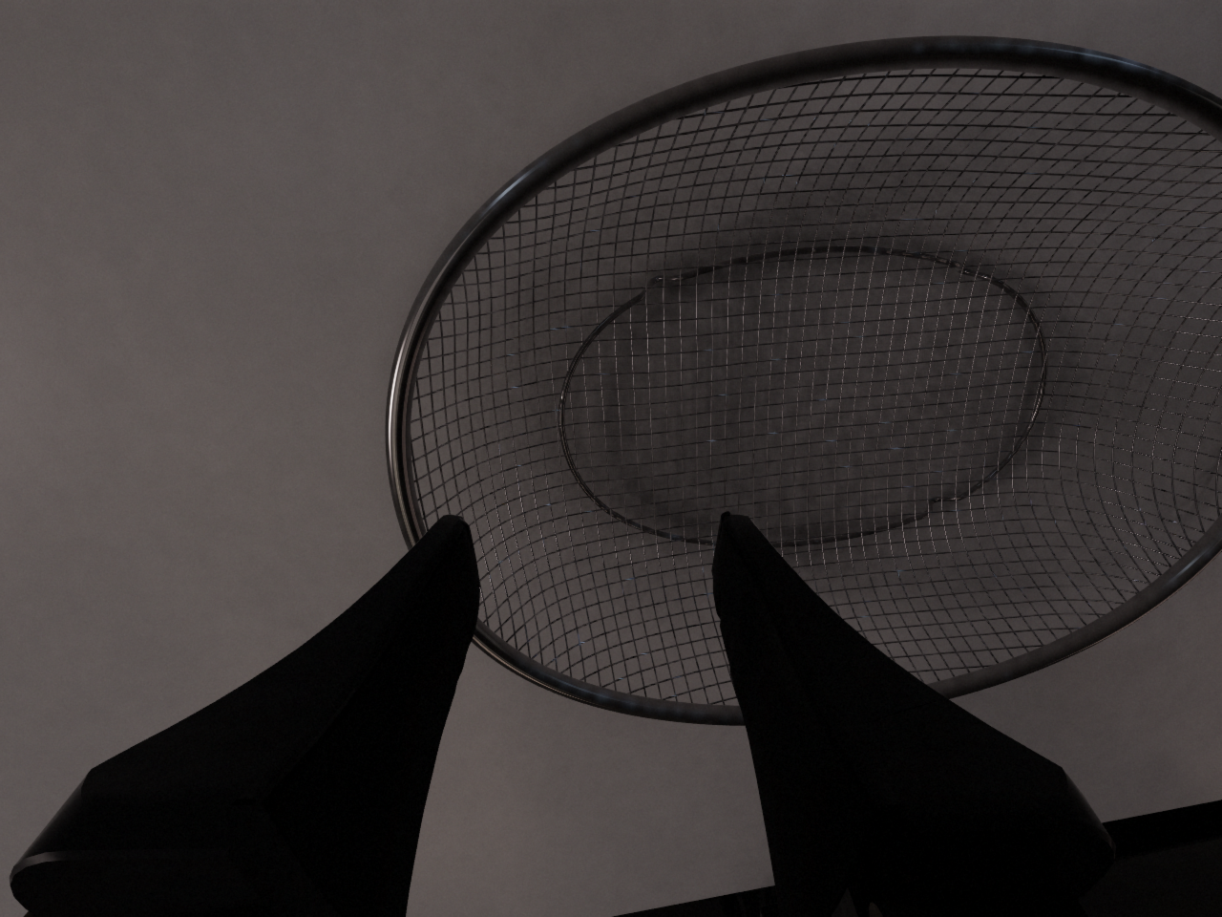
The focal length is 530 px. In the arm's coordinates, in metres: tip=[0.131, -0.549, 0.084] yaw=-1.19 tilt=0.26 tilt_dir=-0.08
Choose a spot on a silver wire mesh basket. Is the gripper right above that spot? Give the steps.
Silver wire mesh basket: at (626, 121)
Where the gripper would land: (573, 431)
Gap right in the picture ≈ 0.012 m
Gap up in the picture ≈ 0.093 m
Picture right, in the arm's axes = (cos(yaw), sin(yaw)) = (cos(-1.19), sin(-1.19)) = (0.372, -0.928)
Picture up, in the arm's axes = (-sin(yaw), cos(yaw)) = (0.928, 0.372)
Move = gap right * picture right + gap up * picture up = 0.012 * (0.372, -0.928) + 0.093 * (0.928, 0.372) = (0.091, 0.023) m
Goal = tip + move = (0.131, -0.549) + (0.091, 0.023) = (0.222, -0.526) m
Distance to move = sqrt(0.091^2 + 0.023^2) = 0.094 m
Lined up (within 0.02 m)? 0.094 >= 0.02, so no
